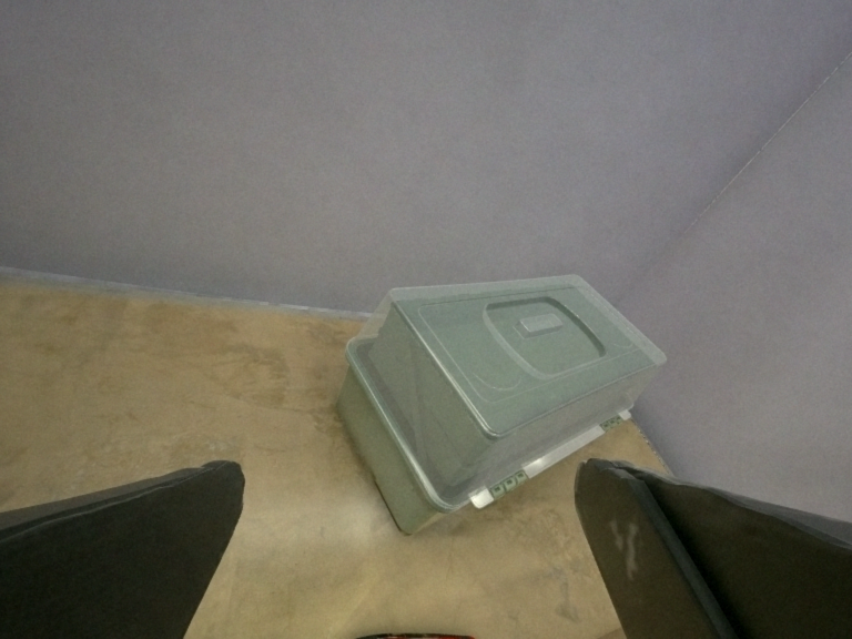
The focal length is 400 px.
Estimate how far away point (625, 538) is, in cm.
7.1
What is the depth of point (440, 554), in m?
0.461
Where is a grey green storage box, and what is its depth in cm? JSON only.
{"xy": [462, 407], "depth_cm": 35.4}
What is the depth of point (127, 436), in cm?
41.8
